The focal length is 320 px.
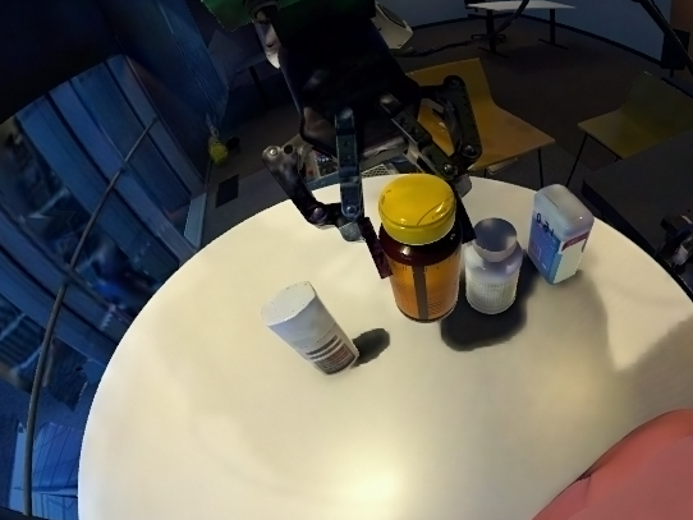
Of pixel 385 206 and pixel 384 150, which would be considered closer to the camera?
pixel 385 206

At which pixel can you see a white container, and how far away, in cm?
(331, 358), 29.0 cm

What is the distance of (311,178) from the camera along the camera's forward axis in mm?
1867

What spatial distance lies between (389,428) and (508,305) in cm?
16.7

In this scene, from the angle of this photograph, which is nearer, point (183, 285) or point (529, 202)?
point (529, 202)

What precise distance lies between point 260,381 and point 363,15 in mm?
361

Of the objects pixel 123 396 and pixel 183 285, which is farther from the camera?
pixel 183 285

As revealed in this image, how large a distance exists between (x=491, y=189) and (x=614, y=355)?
27.4 cm

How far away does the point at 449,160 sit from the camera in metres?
0.174

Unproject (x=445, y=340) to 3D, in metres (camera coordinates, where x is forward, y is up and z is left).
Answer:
(0.301, -0.081, -0.098)

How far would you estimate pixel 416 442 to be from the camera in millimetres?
248

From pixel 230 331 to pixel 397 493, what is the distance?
28.4 centimetres

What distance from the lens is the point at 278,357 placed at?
0.352m

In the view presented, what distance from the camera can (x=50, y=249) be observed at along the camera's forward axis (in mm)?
931

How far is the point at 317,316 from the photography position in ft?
0.807

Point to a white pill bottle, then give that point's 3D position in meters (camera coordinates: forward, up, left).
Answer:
(483,284), at (0.265, -0.022, -0.121)

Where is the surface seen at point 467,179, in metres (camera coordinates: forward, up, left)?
(0.177, 0.048, -0.072)

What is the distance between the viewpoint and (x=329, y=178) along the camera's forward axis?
1.844 metres

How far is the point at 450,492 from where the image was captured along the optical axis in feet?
0.685
